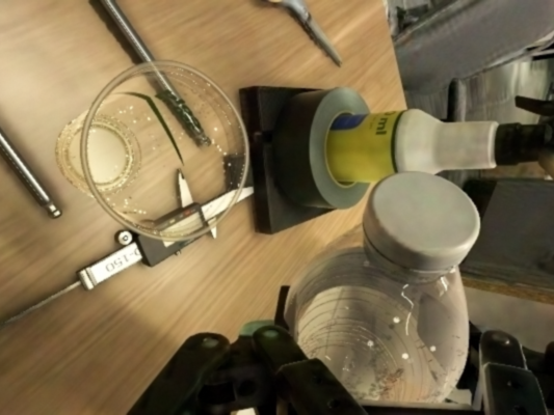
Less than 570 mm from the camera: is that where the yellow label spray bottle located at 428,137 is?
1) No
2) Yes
2
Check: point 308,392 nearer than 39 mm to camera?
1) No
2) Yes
1
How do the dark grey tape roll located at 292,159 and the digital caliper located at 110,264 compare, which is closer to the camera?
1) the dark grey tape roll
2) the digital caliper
2
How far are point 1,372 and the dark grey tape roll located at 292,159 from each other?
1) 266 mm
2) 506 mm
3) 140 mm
1
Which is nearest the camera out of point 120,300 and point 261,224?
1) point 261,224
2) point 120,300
2
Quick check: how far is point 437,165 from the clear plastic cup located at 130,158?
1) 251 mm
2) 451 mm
1
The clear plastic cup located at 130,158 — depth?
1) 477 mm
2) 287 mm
2
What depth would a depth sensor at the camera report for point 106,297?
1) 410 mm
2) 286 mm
2
